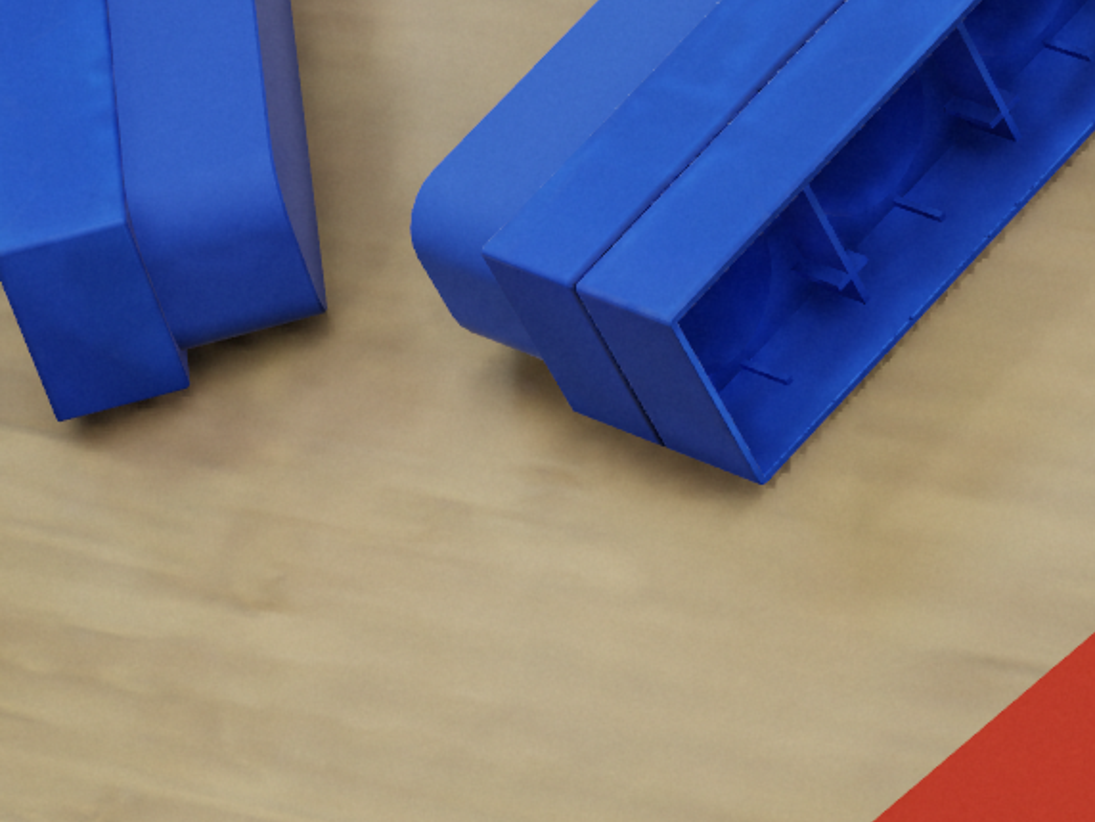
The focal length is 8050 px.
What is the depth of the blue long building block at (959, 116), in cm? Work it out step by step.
True size ≈ 3.6 cm
Edge pixels: (841, 6), (1039, 191)
Size in pixels = sqrt((1039 - 841)^2 + (191 - 6)^2) = 271 px
Depth = focal length * true size / size in pixels = 8050 * 3.6 / 271 = 106.9 cm
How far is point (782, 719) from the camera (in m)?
1.012
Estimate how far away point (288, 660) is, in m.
1.055
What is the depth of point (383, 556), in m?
1.063
